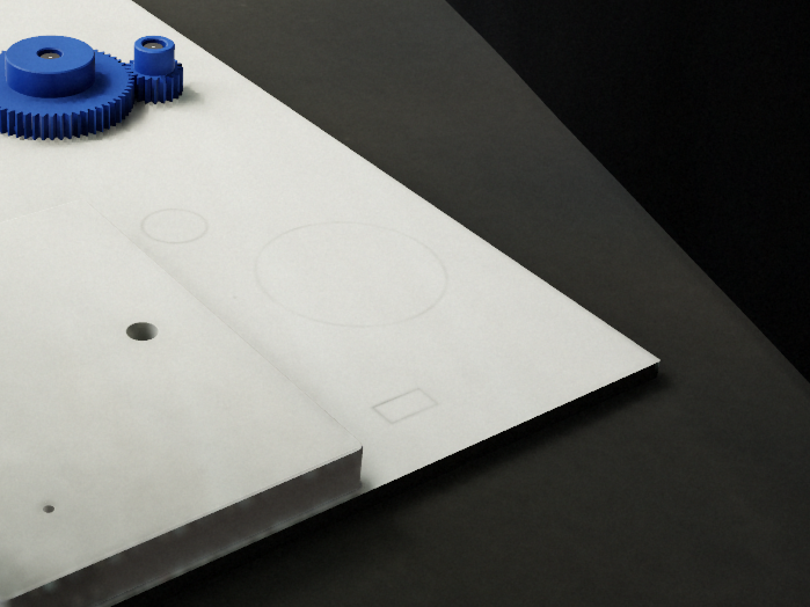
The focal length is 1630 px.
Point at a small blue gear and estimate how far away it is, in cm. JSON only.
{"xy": [158, 65], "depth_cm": 61.4}
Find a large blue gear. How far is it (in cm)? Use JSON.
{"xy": [50, 87], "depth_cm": 59.4}
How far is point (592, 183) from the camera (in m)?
0.594
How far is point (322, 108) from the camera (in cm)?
63.7
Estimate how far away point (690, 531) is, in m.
0.430
